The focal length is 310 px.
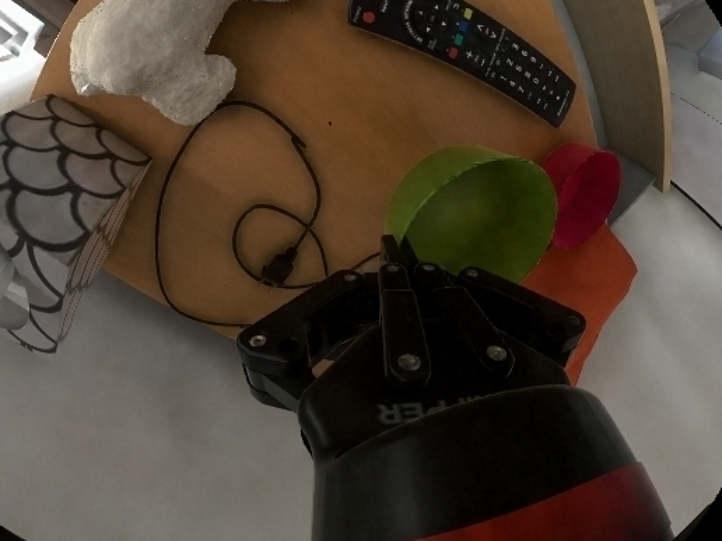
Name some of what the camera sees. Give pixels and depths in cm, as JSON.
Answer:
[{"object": "white plush toy", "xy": [147, 14], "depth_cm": 7.5}, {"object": "black remote control", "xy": [386, 9], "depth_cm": 14.1}, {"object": "black cable", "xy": [274, 270], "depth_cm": 26.6}]

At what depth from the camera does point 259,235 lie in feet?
0.841

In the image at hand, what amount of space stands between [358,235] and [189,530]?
0.328 m

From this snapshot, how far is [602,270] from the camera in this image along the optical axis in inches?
12.06

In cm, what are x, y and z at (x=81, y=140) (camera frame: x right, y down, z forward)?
(-18.2, -8.4, 13.1)

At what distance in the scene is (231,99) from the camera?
0.584 ft

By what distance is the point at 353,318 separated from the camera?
4.97 inches

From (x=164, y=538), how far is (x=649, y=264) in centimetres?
95.3

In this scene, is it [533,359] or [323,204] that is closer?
[533,359]

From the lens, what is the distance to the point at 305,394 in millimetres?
77

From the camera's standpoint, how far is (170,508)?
7.32 inches

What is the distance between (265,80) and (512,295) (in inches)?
7.71

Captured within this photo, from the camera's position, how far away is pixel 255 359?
3.36 inches

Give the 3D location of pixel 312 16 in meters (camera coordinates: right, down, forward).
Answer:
(-0.028, -0.166, 0.153)

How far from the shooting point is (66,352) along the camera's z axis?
18.9 cm

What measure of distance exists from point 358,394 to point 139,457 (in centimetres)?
27.2

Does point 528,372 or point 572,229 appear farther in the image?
point 572,229

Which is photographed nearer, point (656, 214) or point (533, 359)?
point (533, 359)
